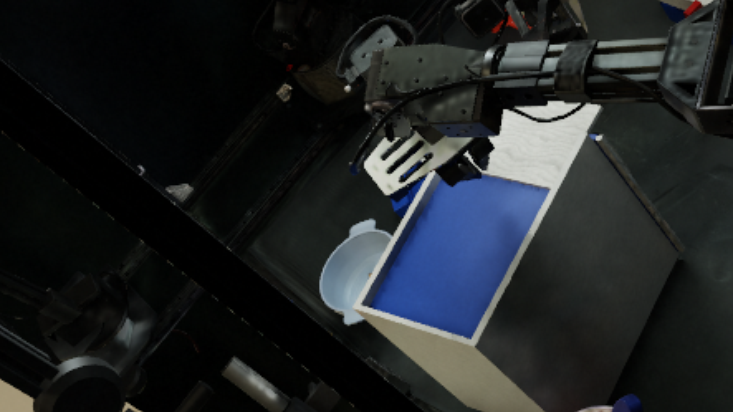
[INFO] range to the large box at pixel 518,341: 1.2 m
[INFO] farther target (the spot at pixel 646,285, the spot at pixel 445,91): The spot at pixel 646,285
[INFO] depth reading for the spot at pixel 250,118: 2.0 m
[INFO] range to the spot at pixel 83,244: 1.9 m
